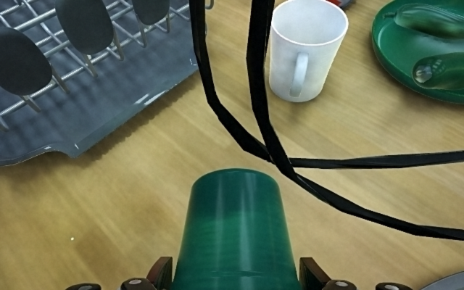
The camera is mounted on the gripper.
Question: For the white mug, give the up-or-down offset from the gripper's boresight in the wrist image.
Answer: 17.1 cm up.

Question: How far from the camera would you say the white mug is?
Answer: 25.7 cm from the camera.

Question: The dark green vegetable located at column 431, row 72 on the left side of the tool?
Answer: No

Question: Should the TCP slide left or right to align with the white mug?
Answer: The white mug? right.

Question: Would the gripper still be short of the dark green vegetable located at column 431, row 72 after advancing 4 cm in the direction it points?
Answer: Yes

